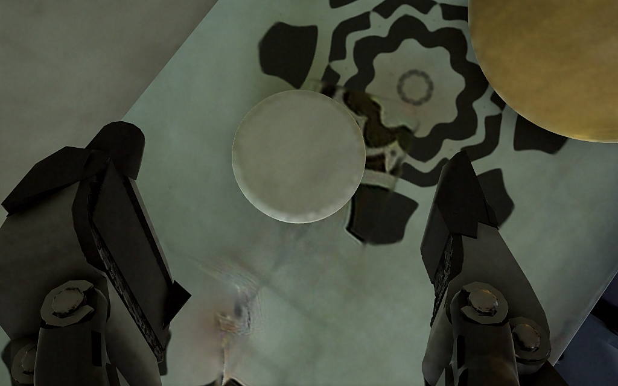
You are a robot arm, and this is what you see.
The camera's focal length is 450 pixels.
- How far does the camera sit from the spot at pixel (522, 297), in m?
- approximately 0.094 m
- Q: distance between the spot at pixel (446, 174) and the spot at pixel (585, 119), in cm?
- approximately 11.0 cm
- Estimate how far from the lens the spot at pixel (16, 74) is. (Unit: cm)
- approximately 15.7 cm
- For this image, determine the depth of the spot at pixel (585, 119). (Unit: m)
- approximately 0.190 m
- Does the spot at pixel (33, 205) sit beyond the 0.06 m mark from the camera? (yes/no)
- yes
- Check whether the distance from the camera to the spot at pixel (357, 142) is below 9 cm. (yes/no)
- no
